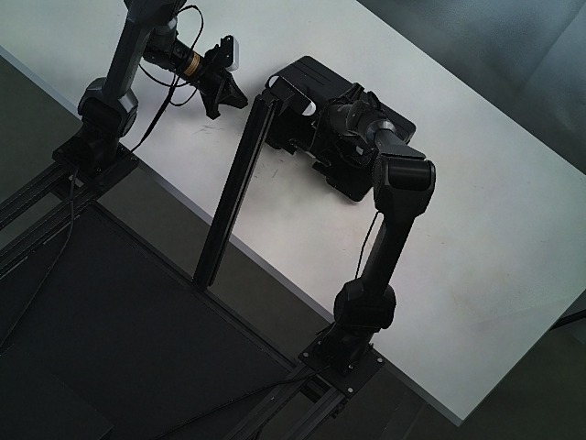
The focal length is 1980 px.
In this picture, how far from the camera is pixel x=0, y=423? The estimated depth of pixel x=0, y=423 from the camera is 3.30 m.
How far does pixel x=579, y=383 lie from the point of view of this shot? The photo places pixel x=579, y=383 at a depth of 4.68 m.
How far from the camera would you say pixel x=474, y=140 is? Judging by eye, pixel x=474, y=140 is 4.03 m from the camera.
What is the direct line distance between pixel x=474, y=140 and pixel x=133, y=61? The Euclidean distance from pixel x=474, y=140 to pixel x=133, y=61 measures 0.84 m.
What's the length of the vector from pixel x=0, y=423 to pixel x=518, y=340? In the real scene, pixel x=0, y=423 and pixel x=518, y=340 are separated by 1.03 m, point to point.
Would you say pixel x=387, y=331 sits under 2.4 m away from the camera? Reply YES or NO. NO
